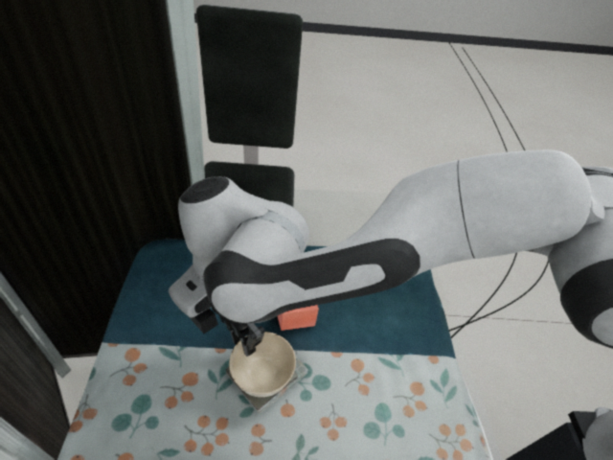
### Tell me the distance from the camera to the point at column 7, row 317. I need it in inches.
41.6 in

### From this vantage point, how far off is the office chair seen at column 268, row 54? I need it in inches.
52.5 in

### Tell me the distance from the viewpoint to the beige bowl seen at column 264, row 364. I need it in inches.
30.1 in

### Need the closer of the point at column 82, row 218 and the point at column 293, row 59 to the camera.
the point at column 82, row 218

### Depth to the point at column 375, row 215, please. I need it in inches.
16.9 in

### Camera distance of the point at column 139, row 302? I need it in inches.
33.8 in

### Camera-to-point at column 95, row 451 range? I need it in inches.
26.0 in

